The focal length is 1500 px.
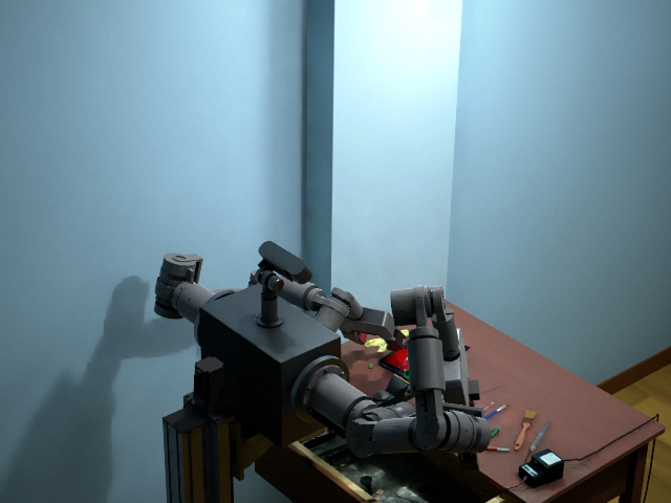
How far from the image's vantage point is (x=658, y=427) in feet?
13.35

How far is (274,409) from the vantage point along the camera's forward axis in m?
3.48

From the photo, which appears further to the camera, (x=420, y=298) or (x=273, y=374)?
(x=273, y=374)

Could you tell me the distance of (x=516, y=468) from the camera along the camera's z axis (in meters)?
3.90

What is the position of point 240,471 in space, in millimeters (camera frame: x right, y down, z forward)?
(-227, 525, 3580)

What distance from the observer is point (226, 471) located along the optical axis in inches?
140.10

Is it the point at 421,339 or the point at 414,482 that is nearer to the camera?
the point at 421,339

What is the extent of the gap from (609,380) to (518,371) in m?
1.51

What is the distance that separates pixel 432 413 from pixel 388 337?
45.55 inches

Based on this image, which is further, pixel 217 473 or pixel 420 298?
pixel 217 473

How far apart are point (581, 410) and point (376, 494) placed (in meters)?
0.61

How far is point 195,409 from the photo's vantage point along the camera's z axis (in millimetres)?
3536

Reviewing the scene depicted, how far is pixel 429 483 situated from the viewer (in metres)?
4.13

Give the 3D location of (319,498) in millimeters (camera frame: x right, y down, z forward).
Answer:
(-43, 658, 3989)

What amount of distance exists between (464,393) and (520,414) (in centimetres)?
96.6

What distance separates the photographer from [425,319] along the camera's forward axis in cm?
308.1

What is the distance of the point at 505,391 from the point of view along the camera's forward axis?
13.816 ft
